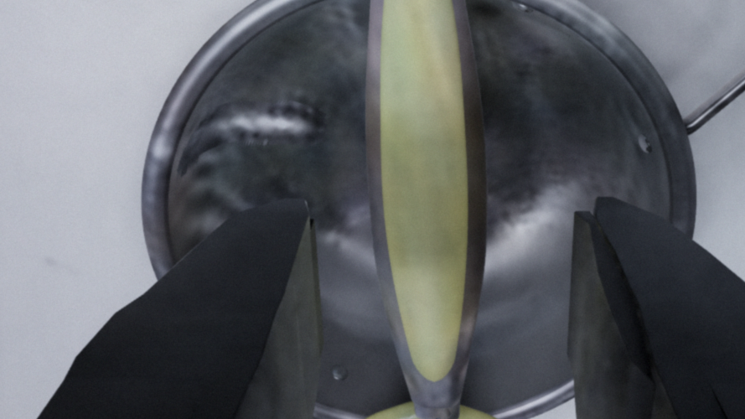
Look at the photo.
Which is closest to the gripper fingers — the surface at (367,370) or the slender utensil?
Relative to the fingertips, the closer of the surface at (367,370) and the slender utensil is the slender utensil.
